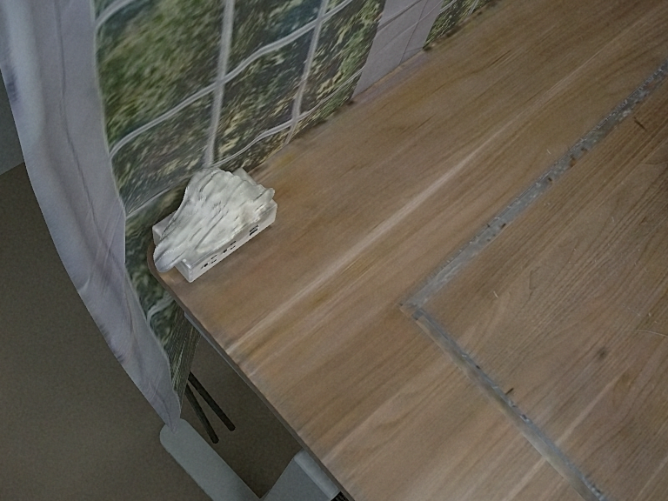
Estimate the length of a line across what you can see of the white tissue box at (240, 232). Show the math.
Physical size ~ 14.3 cm
Opposite edges: (182, 274), (277, 206)
Apparent size = sqrt((277 - 182)**2 + (274 - 206)**2) = 117 px
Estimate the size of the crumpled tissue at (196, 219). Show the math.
Physical size ~ 14.2 cm
Opposite edges: (153, 259), (241, 179)
Apparent size = sqrt((241 - 153)**2 + (259 - 179)**2) = 119 px
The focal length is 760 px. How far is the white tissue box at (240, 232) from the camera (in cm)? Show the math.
Distance from the camera = focal length * physical size / apparent size = 760 * 14.3 / 117 = 92.9 cm
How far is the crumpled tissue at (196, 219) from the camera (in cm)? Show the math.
Distance from the camera = focal length * physical size / apparent size = 760 * 14.2 / 119 = 90.7 cm
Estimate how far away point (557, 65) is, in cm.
118.3
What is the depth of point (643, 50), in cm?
123.0
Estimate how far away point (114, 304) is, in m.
0.809
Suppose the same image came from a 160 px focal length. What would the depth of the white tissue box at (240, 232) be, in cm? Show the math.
Distance from the camera = focal length * physical size / apparent size = 160 * 14.3 / 117 = 19.6 cm
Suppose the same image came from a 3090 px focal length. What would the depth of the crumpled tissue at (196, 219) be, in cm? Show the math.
Distance from the camera = focal length * physical size / apparent size = 3090 * 14.2 / 119 = 368.7 cm
